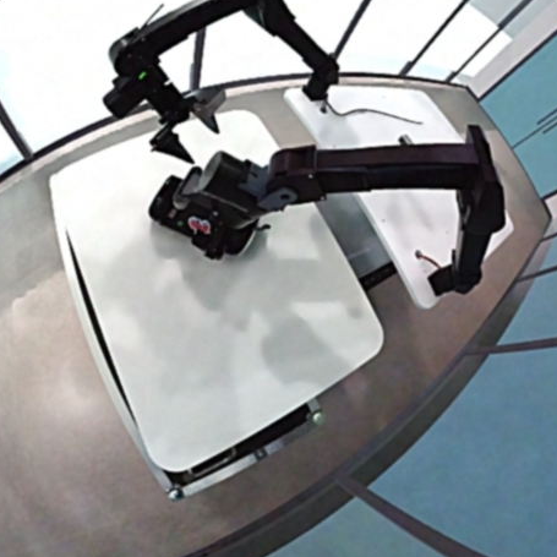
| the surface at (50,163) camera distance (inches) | 45.6 |
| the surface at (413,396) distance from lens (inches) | 53.6 |
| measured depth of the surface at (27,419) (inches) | 32.5 |
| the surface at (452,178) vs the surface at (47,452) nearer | surface at (452,178) |
